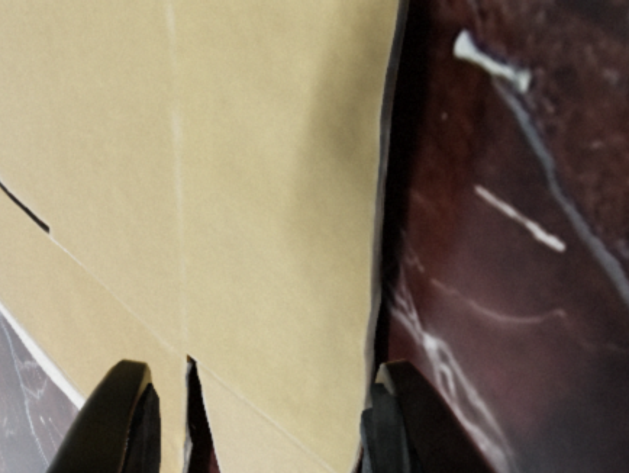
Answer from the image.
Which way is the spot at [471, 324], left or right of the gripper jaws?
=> Going by the photo, right.
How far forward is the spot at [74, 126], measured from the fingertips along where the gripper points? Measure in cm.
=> Close to 9.7 cm.
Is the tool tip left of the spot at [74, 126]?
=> No.
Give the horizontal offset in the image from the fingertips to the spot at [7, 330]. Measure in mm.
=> Probably 98 mm left.
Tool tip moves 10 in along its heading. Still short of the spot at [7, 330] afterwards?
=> No.
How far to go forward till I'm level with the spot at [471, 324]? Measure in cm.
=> Approximately 2.8 cm.
